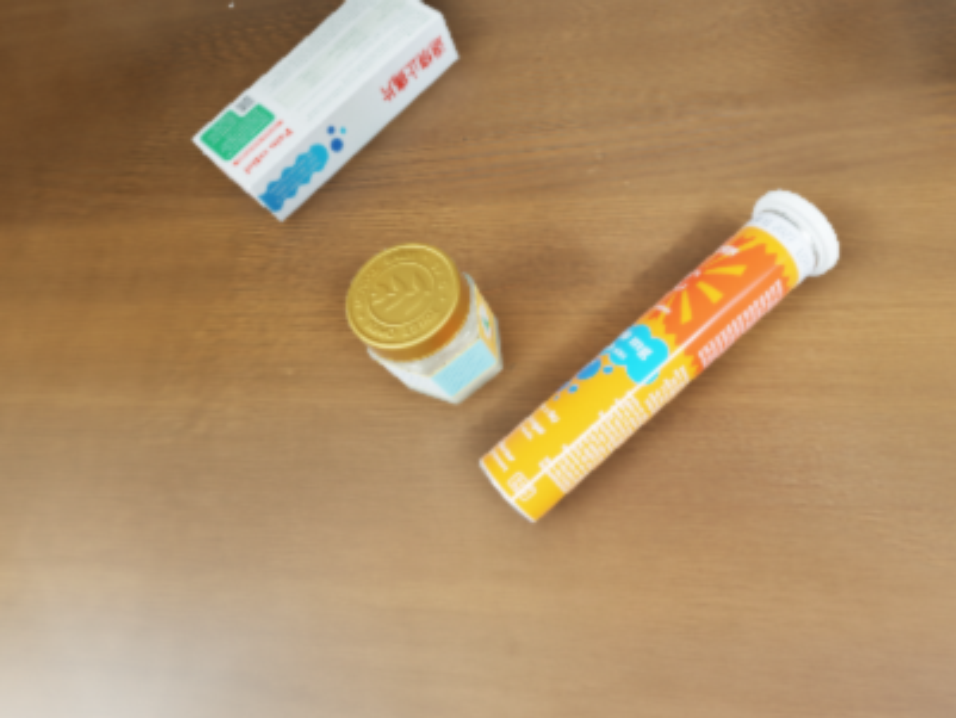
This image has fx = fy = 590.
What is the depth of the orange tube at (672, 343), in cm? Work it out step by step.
True size ~ 13.1 cm
Endpoints: (501, 496), (803, 227)
Size in pixels = sqrt((803 - 501)**2 + (496 - 227)**2) = 404 px
Distance from the camera = focal length * true size / size in pixels = 590 * 13.1 / 404 = 19.1 cm
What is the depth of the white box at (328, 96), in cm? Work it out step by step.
True size ~ 12.1 cm
Endpoints: (235, 181), (428, 7)
Size in pixels = sqrt((428 - 235)**2 + (181 - 7)**2) = 260 px
Distance from the camera = focal length * true size / size in pixels = 590 * 12.1 / 260 = 27.5 cm
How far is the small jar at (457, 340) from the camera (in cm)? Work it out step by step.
True size ~ 4.2 cm
Endpoints: (405, 383), (493, 313)
Size in pixels = sqrt((493 - 405)**2 + (383 - 313)**2) = 112 px
Distance from the camera = focal length * true size / size in pixels = 590 * 4.2 / 112 = 22.1 cm
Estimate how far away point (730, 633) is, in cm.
18.2
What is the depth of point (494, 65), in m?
0.290
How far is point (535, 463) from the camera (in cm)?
18.4
